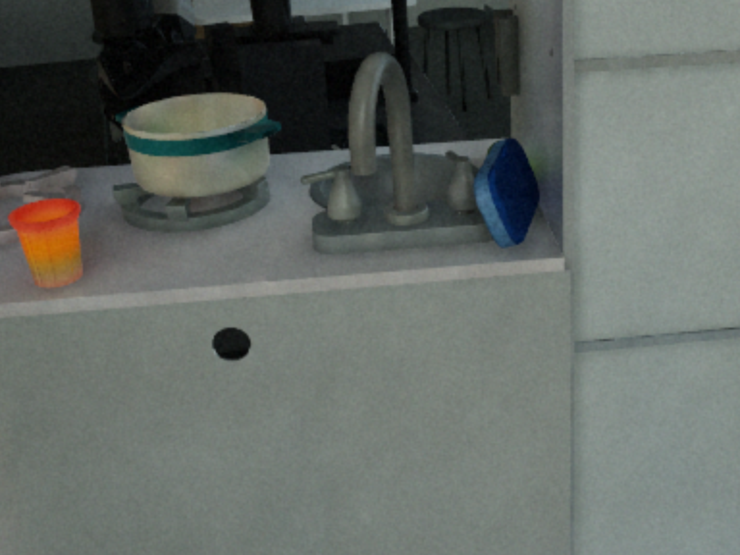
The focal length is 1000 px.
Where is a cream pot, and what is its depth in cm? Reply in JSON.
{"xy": [232, 130], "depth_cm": 84.8}
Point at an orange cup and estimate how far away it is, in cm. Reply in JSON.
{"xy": [54, 236], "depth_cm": 75.1}
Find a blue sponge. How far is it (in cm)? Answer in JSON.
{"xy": [500, 197], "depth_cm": 78.2}
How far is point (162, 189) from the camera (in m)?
0.86
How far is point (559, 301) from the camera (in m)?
0.81
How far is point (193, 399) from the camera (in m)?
0.80
